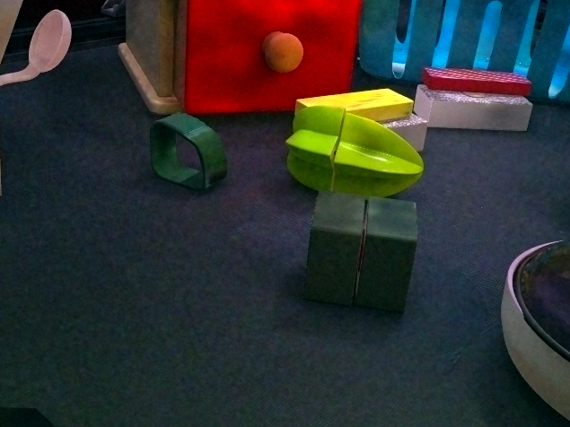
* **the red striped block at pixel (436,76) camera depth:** 53.8cm
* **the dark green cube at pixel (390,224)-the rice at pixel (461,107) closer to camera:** the dark green cube
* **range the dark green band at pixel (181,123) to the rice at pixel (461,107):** 22.0cm
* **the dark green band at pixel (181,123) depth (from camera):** 41.1cm
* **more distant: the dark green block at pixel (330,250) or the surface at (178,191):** the surface at (178,191)
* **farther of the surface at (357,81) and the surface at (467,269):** the surface at (357,81)
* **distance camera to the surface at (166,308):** 31.2cm
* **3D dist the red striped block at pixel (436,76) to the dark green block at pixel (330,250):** 26.9cm
